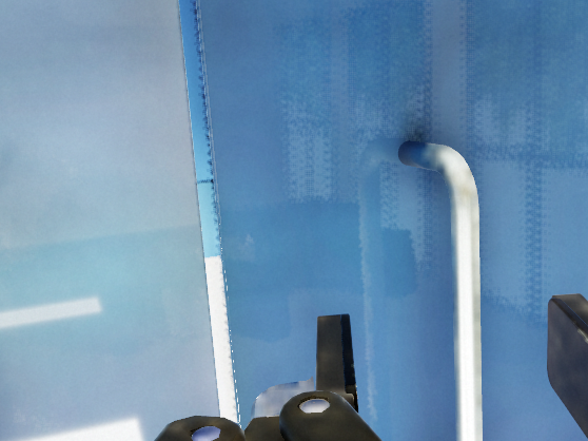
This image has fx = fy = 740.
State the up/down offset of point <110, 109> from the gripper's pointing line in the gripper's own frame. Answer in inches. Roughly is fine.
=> 2 up
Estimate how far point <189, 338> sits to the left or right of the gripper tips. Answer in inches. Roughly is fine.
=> 2 to the left
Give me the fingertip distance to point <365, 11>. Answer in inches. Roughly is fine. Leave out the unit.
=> 3
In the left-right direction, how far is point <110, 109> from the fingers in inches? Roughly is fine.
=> 3 to the left
